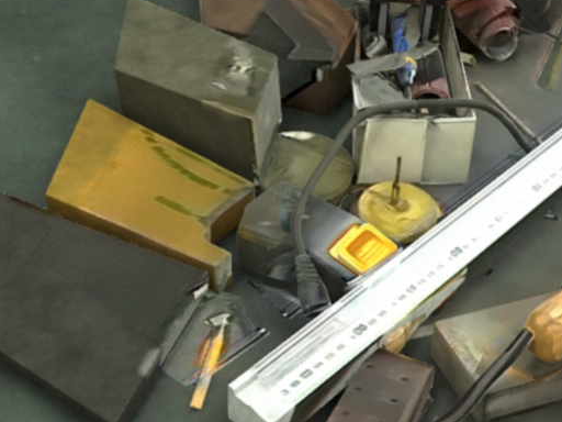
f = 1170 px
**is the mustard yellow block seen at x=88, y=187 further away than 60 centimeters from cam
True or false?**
True

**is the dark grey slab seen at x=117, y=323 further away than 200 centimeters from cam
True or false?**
False

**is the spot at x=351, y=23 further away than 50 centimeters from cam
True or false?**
True

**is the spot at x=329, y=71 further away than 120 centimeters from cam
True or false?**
False

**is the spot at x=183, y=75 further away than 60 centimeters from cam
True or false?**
True

